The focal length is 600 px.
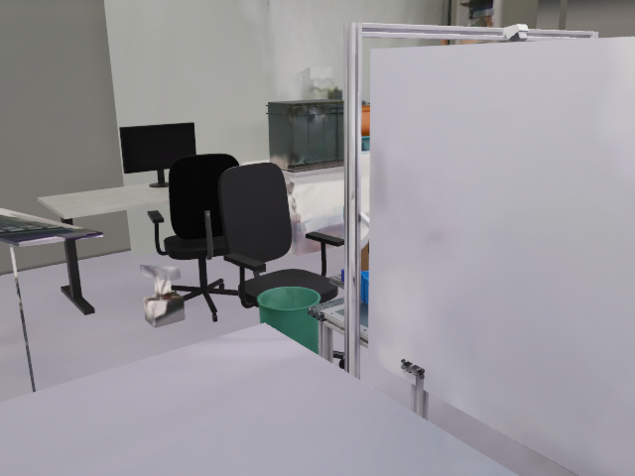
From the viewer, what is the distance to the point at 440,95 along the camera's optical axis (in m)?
1.567

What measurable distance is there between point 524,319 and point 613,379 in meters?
0.239

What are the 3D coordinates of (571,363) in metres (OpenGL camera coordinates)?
(0.588, -0.290, -1.392)

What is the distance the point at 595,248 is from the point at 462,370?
1.798ft

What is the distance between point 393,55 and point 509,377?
92.0 centimetres

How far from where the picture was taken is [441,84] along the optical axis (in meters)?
1.558

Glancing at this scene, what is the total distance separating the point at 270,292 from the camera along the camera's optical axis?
2.563 metres

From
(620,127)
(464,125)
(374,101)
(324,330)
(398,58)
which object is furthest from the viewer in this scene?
(324,330)

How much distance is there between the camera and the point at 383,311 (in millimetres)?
1906

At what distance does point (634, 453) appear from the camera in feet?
4.289

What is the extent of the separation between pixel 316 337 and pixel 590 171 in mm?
1441

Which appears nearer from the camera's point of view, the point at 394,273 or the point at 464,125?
the point at 464,125

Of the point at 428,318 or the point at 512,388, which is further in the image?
the point at 428,318

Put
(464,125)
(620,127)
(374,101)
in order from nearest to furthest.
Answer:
(620,127) → (464,125) → (374,101)

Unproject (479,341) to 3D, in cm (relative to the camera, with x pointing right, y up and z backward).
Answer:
(43.2, -27.6, -160.6)

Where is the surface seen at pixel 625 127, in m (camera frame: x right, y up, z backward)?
(0.613, 0.220, -1.200)

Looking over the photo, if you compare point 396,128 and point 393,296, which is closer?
point 396,128

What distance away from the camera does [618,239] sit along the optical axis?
4.106 ft

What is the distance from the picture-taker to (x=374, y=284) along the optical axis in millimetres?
1917

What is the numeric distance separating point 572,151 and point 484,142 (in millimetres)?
234

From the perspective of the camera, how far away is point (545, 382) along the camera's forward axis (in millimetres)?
1461

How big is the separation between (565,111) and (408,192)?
0.526 metres

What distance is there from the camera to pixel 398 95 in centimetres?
168.7
